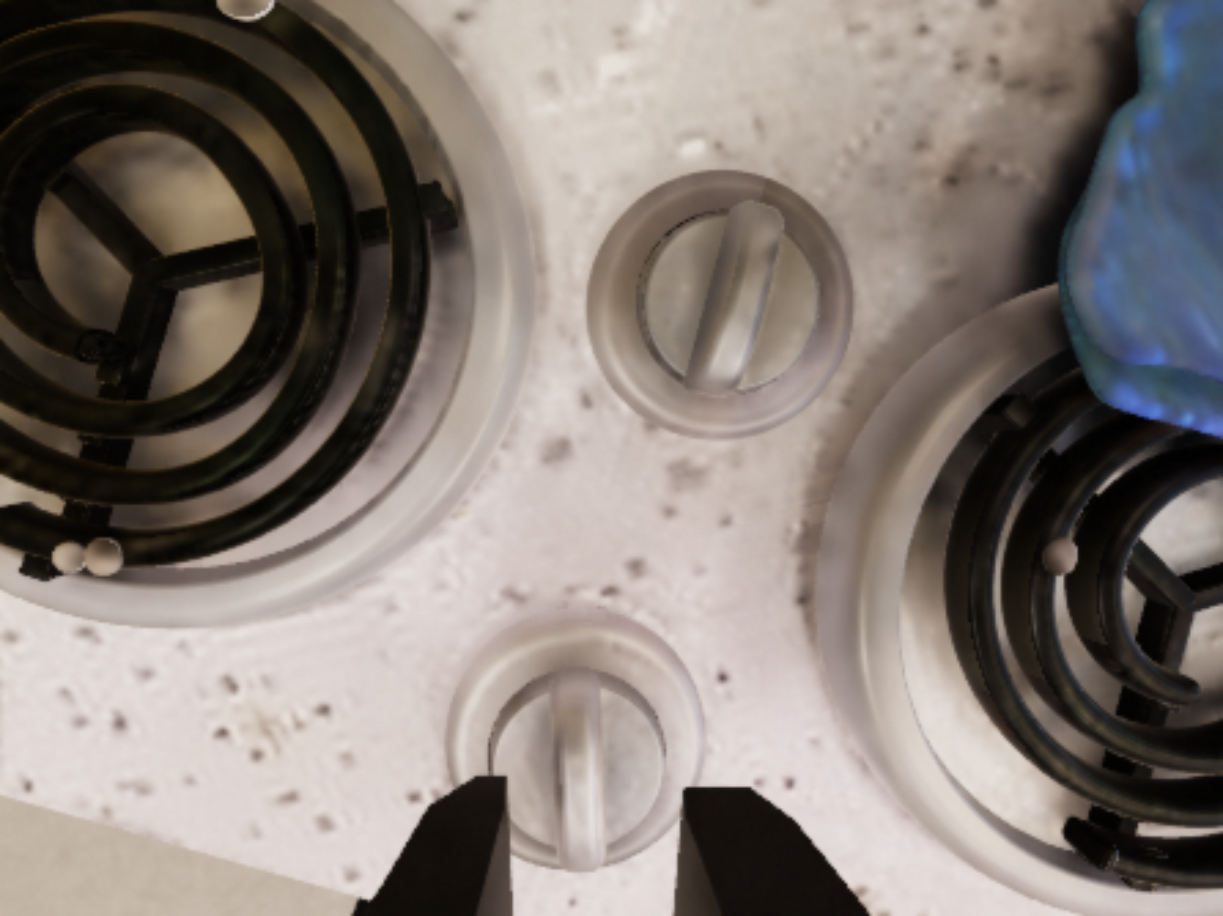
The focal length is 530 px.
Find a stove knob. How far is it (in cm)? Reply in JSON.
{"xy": [574, 725], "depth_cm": 9.4}
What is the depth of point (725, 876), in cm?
6.2
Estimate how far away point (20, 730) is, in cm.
10.9
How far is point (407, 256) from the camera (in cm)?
8.8
